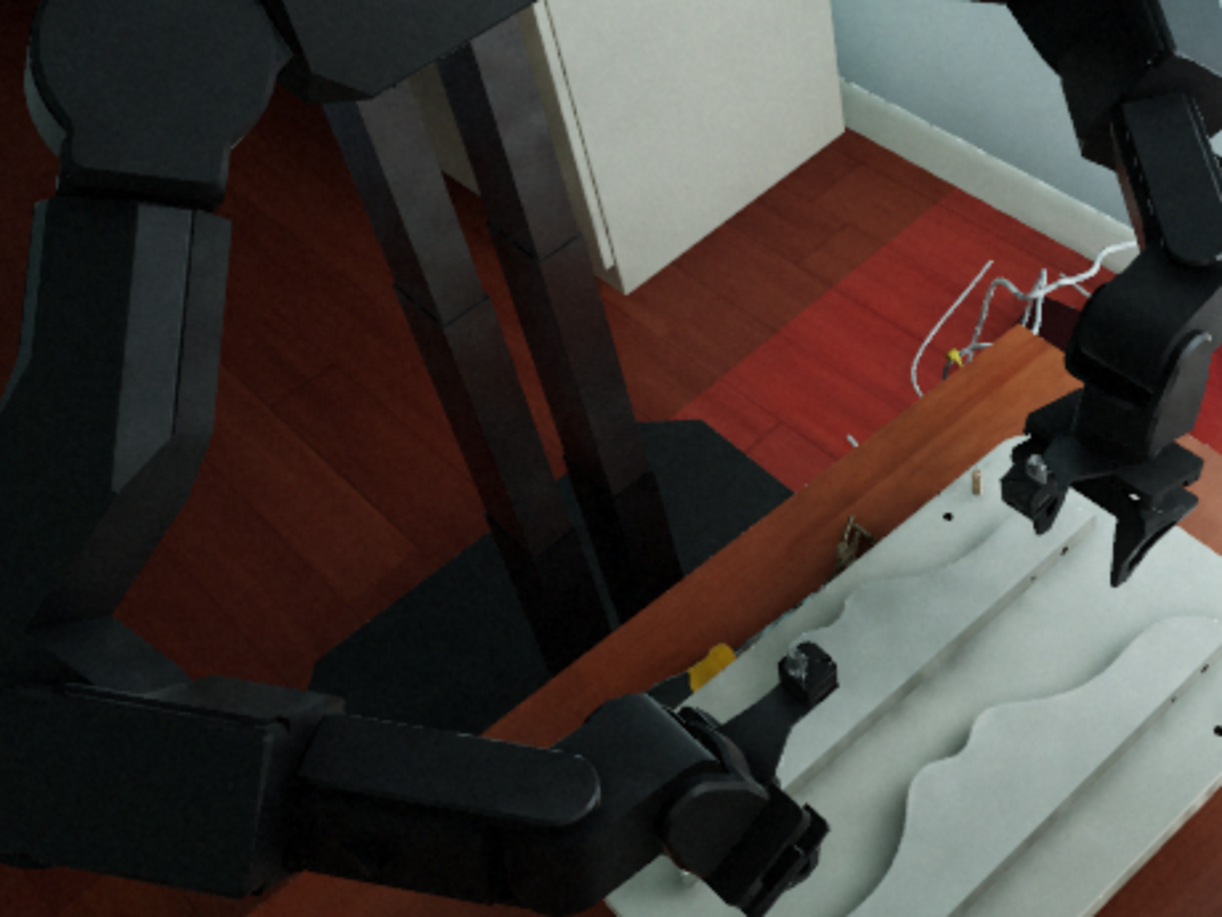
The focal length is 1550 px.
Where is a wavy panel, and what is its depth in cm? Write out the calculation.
Position in the image: (1045, 764)
Endpoints: (945, 760), (1030, 846)
Span in the image = sqrt((1030 - 945)^2 + (846 - 760)^2) = 121 px
Physical span ≈ 7.6 cm
Depth = focal length * physical span / span in the image = 1550 * 7.6 / 121 = 97.4 cm
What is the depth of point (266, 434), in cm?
240.5
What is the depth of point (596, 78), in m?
2.238
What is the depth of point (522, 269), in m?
1.276
